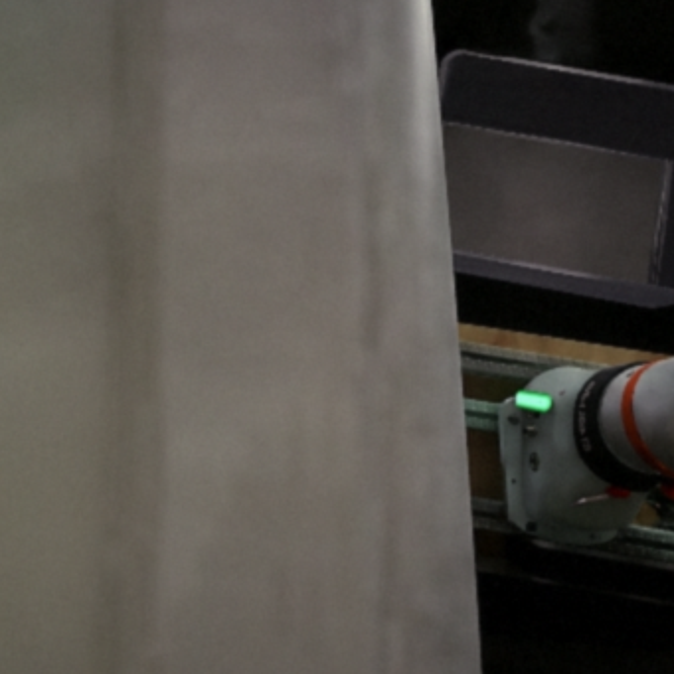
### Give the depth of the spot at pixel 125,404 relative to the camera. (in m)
~0.081 m

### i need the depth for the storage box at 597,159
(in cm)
~111.6 cm

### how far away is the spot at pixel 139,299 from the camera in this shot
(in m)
~0.083 m

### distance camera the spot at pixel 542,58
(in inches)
~39.1 in

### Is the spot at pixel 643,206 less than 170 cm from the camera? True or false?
true

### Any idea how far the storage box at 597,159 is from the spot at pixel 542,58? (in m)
~0.253 m

